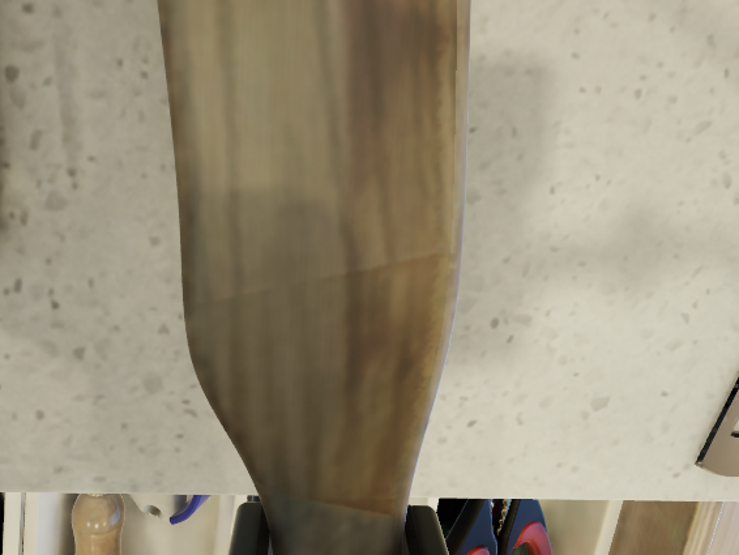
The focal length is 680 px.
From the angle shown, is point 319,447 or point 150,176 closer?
point 319,447

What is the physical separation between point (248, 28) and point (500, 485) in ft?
0.516

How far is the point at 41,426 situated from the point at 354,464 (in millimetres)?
96

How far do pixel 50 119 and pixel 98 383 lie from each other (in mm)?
65

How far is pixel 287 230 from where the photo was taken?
3.61 inches

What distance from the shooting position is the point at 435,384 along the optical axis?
10.6cm

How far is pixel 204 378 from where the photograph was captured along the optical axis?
3.92 inches

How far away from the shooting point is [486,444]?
195 mm

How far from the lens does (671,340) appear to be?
0.640ft

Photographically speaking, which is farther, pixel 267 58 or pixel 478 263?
pixel 478 263

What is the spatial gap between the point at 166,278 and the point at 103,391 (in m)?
0.033

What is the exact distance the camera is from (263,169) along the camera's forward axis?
3.46 inches

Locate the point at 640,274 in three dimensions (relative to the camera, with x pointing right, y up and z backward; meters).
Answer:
(0.071, 0.001, -0.186)

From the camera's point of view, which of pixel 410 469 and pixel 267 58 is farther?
pixel 410 469

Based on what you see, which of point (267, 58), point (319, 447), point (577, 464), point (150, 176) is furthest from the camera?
point (577, 464)

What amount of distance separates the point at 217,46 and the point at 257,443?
0.193ft

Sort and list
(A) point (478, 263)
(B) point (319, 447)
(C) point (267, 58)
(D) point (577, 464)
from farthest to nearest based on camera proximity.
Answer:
(D) point (577, 464)
(A) point (478, 263)
(B) point (319, 447)
(C) point (267, 58)

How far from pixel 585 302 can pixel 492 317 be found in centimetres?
2.5

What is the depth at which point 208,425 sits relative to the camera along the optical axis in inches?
6.88

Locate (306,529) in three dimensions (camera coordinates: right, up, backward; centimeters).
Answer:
(-1.1, -4.0, -11.3)

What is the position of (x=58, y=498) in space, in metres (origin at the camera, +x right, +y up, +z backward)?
(-0.152, -0.106, -0.333)

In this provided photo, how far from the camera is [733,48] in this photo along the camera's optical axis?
16.8cm

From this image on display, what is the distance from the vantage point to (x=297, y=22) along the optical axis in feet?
0.266
